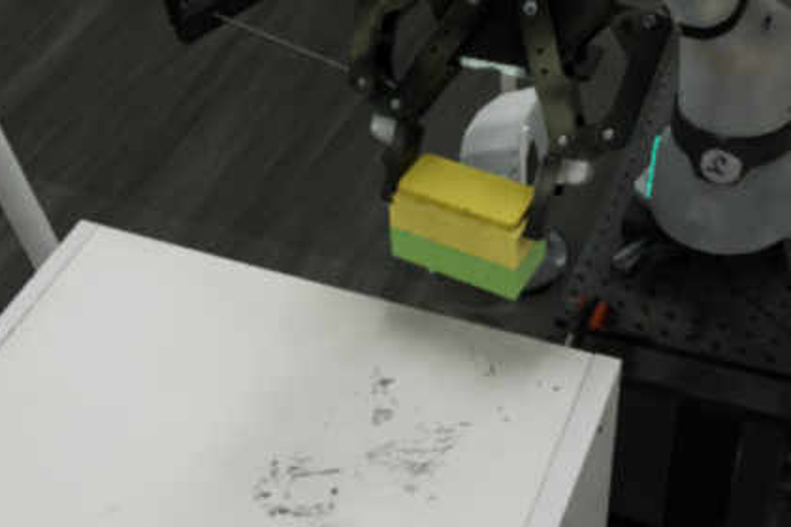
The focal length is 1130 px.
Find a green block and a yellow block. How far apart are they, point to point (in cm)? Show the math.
Green block: pixel (441, 255), depth ~ 51.9 cm
Yellow block: pixel (496, 213), depth ~ 49.0 cm
Gap across the image ~ 2.7 cm
Depth gap = 51.9 - 49.0 = 2.9 cm
Total distance = sqrt(gap across the image**2 + depth gap**2) = sqrt(2.7**2 + 2.9**2) = 4.0 cm
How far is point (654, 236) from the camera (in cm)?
120.9
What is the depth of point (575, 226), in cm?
130.2
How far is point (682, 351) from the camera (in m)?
1.142
